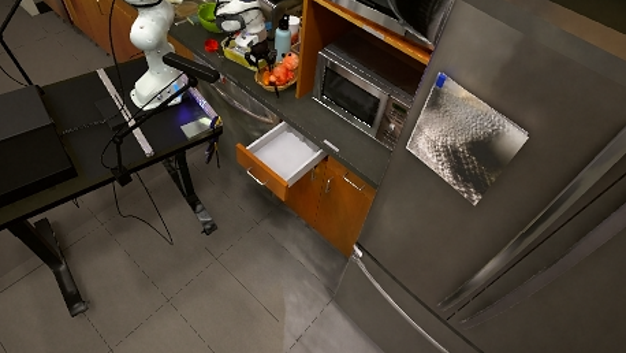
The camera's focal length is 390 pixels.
the fridge papers at (487,147) width estimate (m) = 0.2
lens-to-fridge door at (546,77) distance (m) = 0.7
